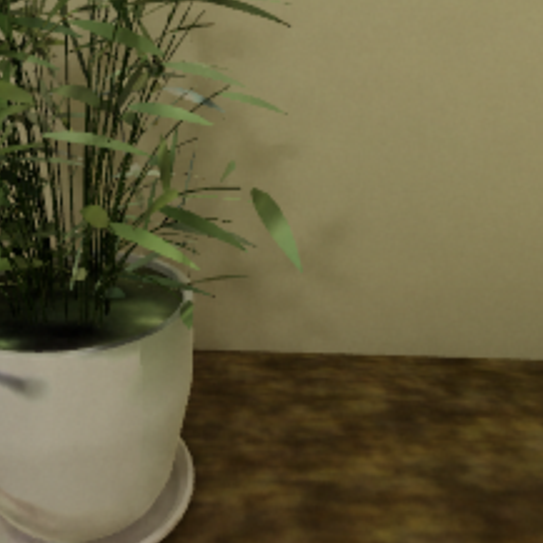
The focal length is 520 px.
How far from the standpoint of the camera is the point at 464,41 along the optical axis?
0.504 meters

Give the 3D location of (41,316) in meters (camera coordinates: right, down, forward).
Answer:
(-0.153, 0.027, 0.324)

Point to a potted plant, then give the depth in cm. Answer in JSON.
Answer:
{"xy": [28, 361], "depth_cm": 27.3}

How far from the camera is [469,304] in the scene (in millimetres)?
612

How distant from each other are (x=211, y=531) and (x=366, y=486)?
125 millimetres

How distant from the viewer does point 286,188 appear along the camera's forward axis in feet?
1.786

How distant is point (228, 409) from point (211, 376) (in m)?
0.054

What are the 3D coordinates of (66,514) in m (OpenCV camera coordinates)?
(-0.134, 0.148, 0.335)

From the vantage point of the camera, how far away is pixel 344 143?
53.1 centimetres

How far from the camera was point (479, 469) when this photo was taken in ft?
1.571

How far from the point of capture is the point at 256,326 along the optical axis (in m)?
0.604

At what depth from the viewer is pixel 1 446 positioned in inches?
11.78

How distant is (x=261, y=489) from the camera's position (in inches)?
17.05

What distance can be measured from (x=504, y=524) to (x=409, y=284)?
23.0 centimetres

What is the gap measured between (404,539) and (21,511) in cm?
25.4
